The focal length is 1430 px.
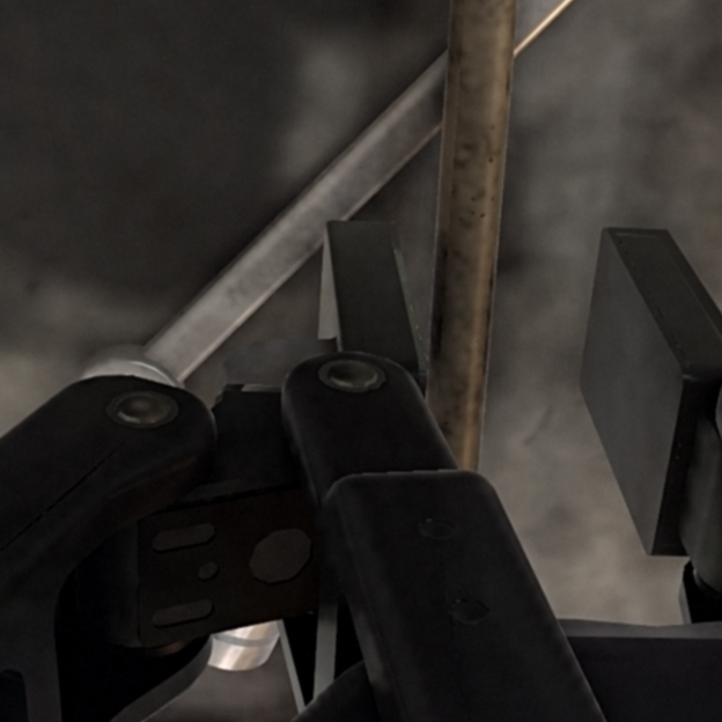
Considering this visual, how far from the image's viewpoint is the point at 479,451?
0.580ft

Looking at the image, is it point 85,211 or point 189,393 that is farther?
point 85,211

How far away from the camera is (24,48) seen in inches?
6.55

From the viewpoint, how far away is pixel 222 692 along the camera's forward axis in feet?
0.702

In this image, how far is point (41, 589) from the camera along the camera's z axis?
0.341 feet

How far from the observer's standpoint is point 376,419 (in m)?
0.119

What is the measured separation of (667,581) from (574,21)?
0.085m

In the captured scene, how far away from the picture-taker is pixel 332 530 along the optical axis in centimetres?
10.4

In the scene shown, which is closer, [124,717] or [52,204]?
[124,717]

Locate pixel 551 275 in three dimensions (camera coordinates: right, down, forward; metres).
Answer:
(0.025, -0.011, 0.186)

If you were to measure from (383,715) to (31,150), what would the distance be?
4.13 inches

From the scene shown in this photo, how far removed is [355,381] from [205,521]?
0.018 meters

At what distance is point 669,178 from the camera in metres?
0.181

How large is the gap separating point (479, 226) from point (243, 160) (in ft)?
0.104

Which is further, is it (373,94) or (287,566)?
(373,94)

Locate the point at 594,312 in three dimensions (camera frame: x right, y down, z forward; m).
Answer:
(0.028, -0.006, 0.173)

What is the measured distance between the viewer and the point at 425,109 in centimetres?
17.0

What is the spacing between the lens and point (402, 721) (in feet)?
0.275

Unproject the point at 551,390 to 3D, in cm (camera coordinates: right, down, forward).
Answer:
(2.6, 0.4, 19.4)

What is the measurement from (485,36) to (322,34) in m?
0.023

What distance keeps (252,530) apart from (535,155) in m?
0.075
